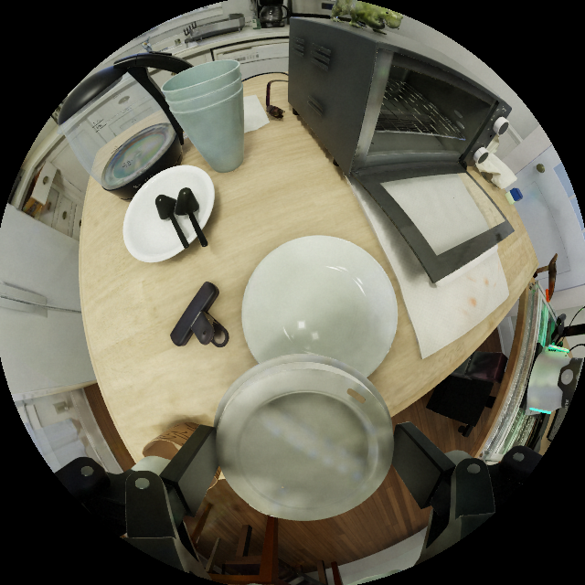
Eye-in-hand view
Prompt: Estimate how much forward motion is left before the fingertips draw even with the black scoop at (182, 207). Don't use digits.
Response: one hundred twenty-seven millimetres

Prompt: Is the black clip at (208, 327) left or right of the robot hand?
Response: left

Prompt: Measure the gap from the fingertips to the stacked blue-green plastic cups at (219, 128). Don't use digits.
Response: two hundred eighty-three millimetres

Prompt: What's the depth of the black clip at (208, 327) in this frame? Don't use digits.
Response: one hundred ninety-five millimetres

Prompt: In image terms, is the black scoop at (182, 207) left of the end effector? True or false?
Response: true

